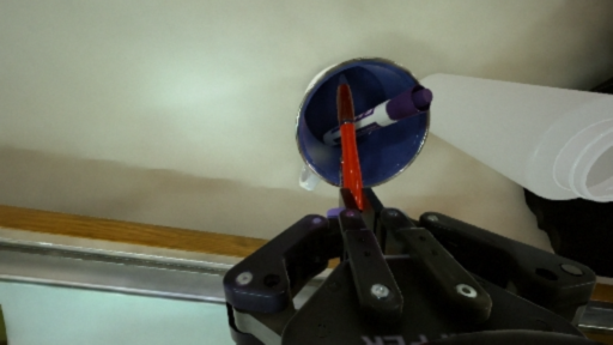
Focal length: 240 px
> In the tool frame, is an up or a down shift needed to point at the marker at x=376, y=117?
Up.
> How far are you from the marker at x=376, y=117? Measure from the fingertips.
0.064 m.
